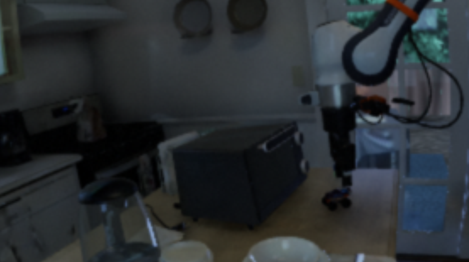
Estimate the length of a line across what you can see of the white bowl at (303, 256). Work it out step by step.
Real span ≈ 13.3 cm
Edge pixels: (248, 260), (318, 260)
Span in pixels = 318 - 248 = 70 px
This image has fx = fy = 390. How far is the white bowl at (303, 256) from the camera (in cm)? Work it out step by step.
Distance = focal length · real span / span in pixels = 390 · 13.3 / 70 = 74.1 cm
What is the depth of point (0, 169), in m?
1.92
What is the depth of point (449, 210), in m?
2.11
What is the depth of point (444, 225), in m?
2.15
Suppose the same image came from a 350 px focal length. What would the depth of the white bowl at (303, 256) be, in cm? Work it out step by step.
Distance = focal length · real span / span in pixels = 350 · 13.3 / 70 = 66.5 cm
